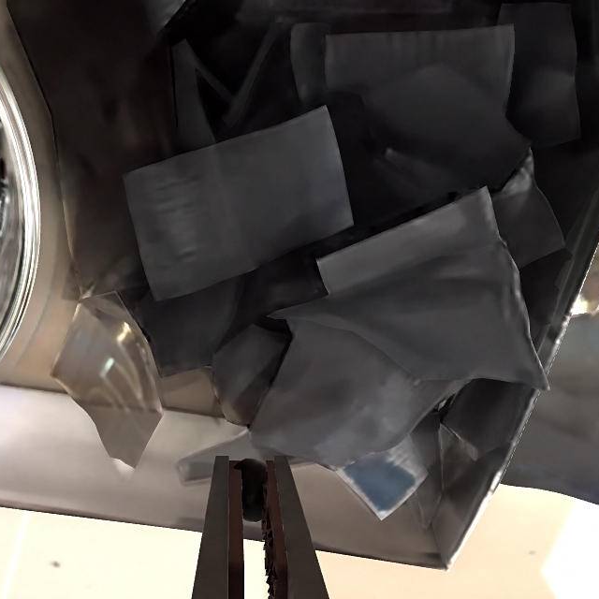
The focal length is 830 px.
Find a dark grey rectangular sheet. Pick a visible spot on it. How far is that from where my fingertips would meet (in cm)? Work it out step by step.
Where the fingertips would meet: pixel (251, 495), depth ≈ 21.1 cm
Dark grey rectangular sheet: pixel (293, 171), depth ≈ 24.6 cm
Forward = object depth - fingertip depth = 24.6 - 21.1 = 3.5 cm
Right of the fingertips ≈ 1.3 cm
Down from the fingertips ≈ -8.8 cm
Distance = sqrt(forward^2 + right^2 + down^2) = sqrt(3.5^2 + 1.3^2 + (-8.8)^2) = 9.6 cm
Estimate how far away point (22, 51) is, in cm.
28.1
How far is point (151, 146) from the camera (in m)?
0.275
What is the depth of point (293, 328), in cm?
27.2
